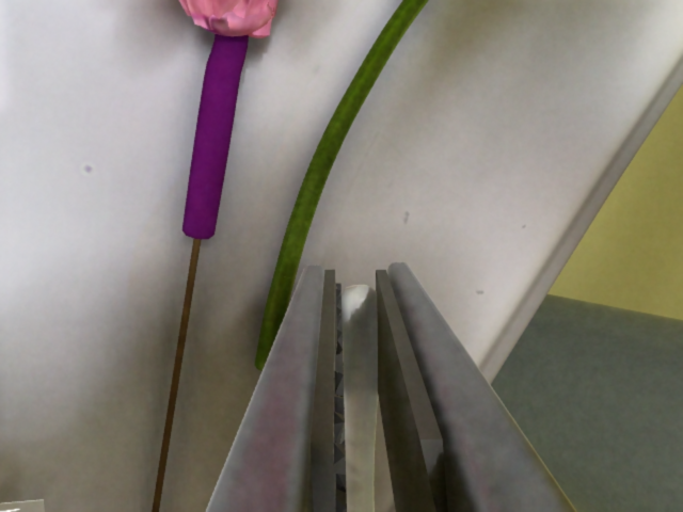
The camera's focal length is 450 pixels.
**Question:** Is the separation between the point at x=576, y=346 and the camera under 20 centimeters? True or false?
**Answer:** false

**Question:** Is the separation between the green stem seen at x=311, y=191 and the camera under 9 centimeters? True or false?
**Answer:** false

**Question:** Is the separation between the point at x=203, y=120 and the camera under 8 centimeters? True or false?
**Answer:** false

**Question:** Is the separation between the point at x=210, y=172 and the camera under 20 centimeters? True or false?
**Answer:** true

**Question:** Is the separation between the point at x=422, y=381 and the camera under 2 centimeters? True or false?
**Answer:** false

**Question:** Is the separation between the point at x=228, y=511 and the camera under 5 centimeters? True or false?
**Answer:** true

